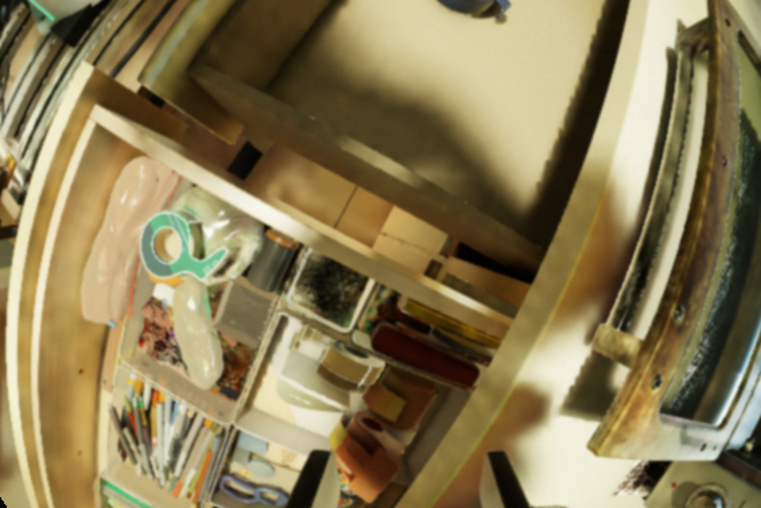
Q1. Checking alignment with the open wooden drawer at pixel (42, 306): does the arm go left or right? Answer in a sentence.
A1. Measured against the claw, the open wooden drawer at pixel (42, 306) lies left.

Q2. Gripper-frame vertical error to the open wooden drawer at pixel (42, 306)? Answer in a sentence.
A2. The up/down offset of the open wooden drawer at pixel (42, 306) from the tool axis, in the tool frame, is 11 millimetres up.

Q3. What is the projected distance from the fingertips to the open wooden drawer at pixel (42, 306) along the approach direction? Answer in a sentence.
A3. The remaining forward travel before the fingers are even with the open wooden drawer at pixel (42, 306) is 72 millimetres.

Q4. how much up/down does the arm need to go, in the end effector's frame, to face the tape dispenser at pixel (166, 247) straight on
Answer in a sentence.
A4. In the gripper frame, the vertical correction needed to align with the tape dispenser at pixel (166, 247) is 62 millimetres up.

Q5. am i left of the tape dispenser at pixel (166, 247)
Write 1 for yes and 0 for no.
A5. 0

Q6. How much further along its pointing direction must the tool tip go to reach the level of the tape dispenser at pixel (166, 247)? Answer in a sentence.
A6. Depth-wise, along the approach, the tape dispenser at pixel (166, 247) lies in front of the fingers by 166 millimetres.

